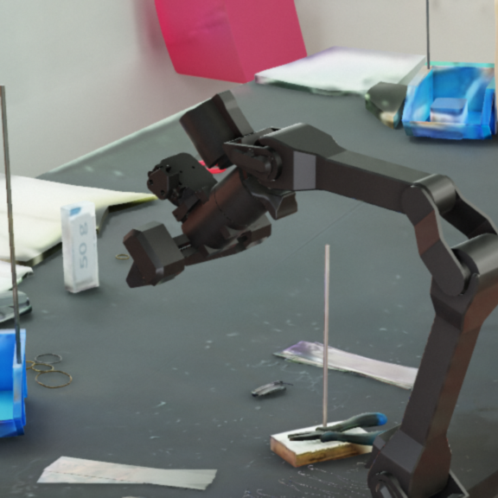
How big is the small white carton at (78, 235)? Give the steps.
Actual size ≈ 12.2 cm
Opposite edges: (77, 202), (82, 291)
Apparent size = sqrt((82 - 77)^2 + (291 - 202)^2) = 89 px
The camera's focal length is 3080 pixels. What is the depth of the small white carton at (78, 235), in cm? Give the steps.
Depth = focal length * actual size / apparent size = 3080 * 12.2 / 89 = 422.2 cm
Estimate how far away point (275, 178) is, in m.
3.15
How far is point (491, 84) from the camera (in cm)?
481.7
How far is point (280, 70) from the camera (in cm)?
516.1
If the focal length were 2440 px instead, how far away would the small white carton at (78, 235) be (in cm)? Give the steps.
Depth = focal length * actual size / apparent size = 2440 * 12.2 / 89 = 334.5 cm
